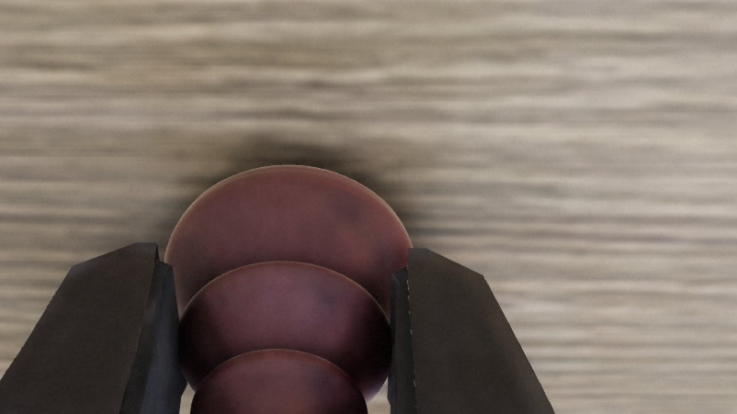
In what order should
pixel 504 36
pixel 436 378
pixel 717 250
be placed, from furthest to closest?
pixel 717 250 → pixel 504 36 → pixel 436 378

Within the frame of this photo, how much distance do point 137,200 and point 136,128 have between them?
0.012m

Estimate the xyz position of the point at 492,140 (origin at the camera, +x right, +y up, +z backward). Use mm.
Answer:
(17, 9, -141)

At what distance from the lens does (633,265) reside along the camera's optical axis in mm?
155

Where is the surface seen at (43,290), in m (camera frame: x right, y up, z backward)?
(-0.050, -0.013, -0.157)

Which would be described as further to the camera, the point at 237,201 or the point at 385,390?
the point at 385,390

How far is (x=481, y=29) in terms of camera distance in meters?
0.130

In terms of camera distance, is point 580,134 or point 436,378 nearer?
point 436,378

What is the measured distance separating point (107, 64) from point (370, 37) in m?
0.034

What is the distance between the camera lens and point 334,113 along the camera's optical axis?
138mm

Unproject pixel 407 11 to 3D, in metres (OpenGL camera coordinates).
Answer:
(0.005, 0.024, -0.129)

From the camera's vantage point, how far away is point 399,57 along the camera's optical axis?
13.3 cm

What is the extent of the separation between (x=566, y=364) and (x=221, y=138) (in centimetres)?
6.8

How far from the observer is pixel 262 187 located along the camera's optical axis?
132 millimetres

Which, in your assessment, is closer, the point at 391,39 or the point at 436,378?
the point at 436,378

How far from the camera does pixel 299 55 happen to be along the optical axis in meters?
0.132

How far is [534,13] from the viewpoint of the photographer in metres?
0.129

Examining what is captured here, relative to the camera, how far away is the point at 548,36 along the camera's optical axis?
13.1 centimetres

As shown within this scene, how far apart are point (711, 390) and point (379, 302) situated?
0.227 feet

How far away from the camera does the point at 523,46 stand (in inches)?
5.19

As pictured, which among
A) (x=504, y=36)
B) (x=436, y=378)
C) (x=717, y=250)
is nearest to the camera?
(x=436, y=378)

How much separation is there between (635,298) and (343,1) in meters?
0.067

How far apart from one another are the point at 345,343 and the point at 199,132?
3.7cm
